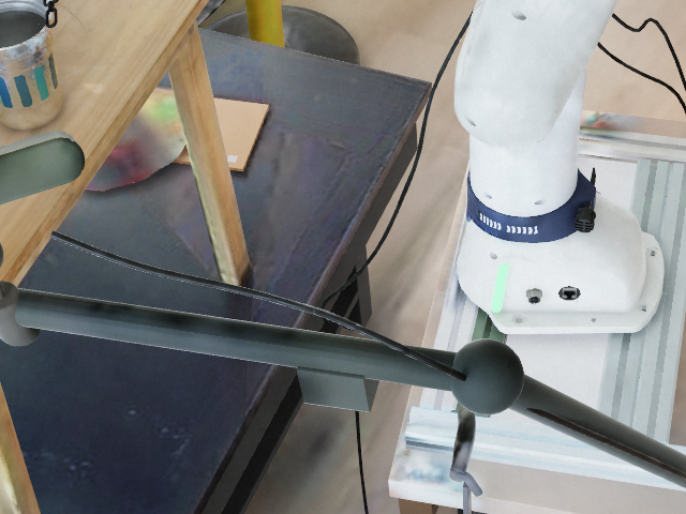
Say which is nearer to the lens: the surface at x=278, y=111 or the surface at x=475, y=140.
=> surface at x=475, y=140
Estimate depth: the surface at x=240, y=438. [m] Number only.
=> 2.14
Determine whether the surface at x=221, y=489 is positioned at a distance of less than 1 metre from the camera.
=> No.
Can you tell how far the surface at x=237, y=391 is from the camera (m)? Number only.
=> 2.17
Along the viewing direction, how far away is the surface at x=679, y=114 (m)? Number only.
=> 3.02
